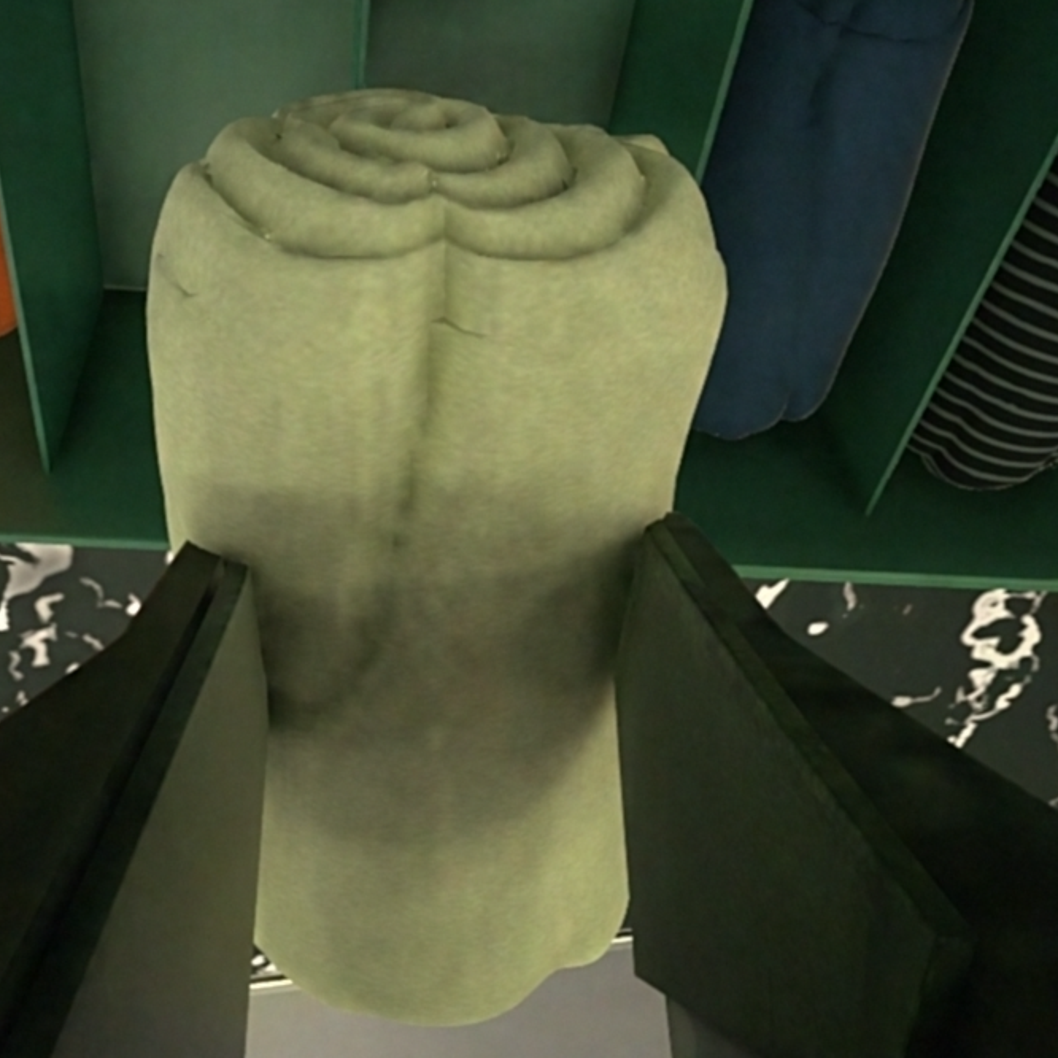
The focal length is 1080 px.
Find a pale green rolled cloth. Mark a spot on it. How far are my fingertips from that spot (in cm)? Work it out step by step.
Where the fingertips would meet: at (430, 666), depth ≈ 11.2 cm
Pale green rolled cloth: at (498, 410), depth ≈ 8.0 cm
Ahead = object depth − fingertip depth = 8.0 − 11.2 = -3.2 cm
Right of the fingertips ≈ 0.4 cm
Down from the fingertips ≈ -2.2 cm
Total distance = √(ahead² + right² + down²) = √((-3.2)² + 0.4² + (-2.2)²) = 3.9 cm
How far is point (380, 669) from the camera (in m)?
0.096
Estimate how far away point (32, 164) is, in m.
0.199
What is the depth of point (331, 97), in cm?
11.6
